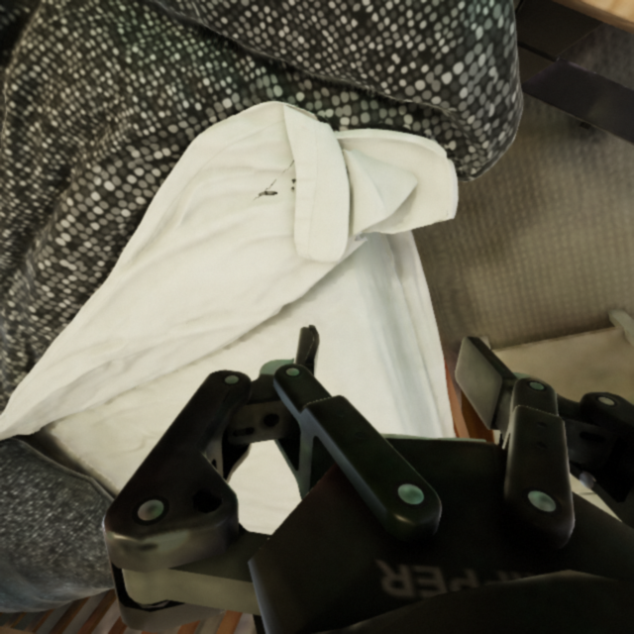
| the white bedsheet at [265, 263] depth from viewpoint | 40.1 cm |
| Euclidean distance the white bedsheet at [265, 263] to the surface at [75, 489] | 61.4 cm |
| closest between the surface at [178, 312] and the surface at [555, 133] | the surface at [178, 312] |
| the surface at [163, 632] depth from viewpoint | 98.5 cm |
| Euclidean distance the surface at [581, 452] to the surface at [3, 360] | 65.8 cm |
